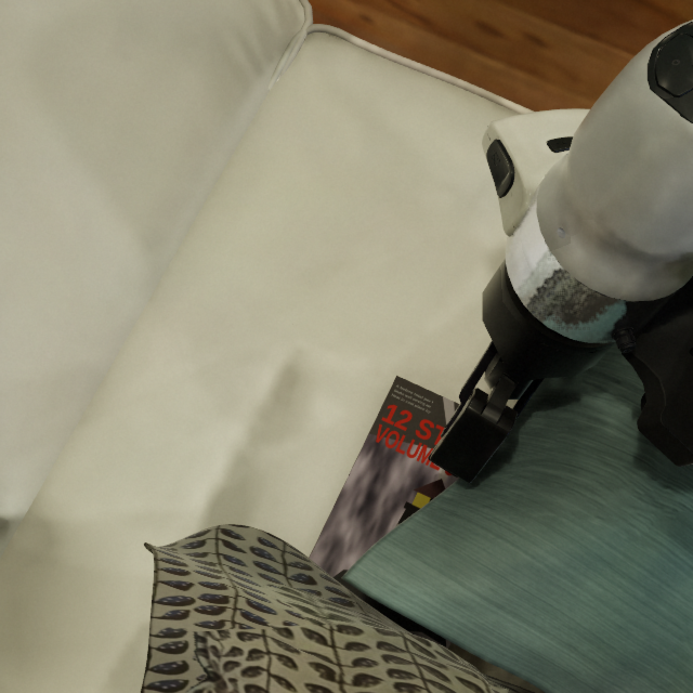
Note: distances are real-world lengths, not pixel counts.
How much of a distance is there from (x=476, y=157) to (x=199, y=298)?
218 millimetres

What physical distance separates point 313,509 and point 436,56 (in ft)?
2.612

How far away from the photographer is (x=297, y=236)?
1147 mm

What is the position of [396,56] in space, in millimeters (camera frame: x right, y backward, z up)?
(36, -1214, 209)

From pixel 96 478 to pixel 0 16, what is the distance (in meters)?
0.334

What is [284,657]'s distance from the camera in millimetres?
804

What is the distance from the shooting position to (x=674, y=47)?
0.733 metres

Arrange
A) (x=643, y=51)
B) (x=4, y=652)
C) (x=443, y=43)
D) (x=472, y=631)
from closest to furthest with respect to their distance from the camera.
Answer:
(x=643, y=51) < (x=472, y=631) < (x=4, y=652) < (x=443, y=43)

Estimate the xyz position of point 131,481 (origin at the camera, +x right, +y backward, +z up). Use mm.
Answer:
(-139, -1089, -87)

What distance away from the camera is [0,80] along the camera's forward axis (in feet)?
3.798

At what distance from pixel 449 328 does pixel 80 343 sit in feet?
0.807

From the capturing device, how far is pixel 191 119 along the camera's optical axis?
117.7 centimetres

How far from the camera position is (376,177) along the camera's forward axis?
1163mm

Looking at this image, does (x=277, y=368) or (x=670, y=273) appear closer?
(x=670, y=273)

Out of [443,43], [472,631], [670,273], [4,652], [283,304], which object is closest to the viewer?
[670,273]

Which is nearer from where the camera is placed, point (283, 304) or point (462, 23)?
point (283, 304)

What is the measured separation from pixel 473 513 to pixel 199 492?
22.3 cm

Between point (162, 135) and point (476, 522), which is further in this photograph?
point (162, 135)

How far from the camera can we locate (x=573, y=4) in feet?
5.874

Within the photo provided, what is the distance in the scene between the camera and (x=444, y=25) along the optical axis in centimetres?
176.9

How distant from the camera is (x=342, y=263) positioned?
113.7 centimetres

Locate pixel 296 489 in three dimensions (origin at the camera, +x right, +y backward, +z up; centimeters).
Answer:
(-3.2, -108.5, -9.2)

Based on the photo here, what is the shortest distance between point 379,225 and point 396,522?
0.703ft
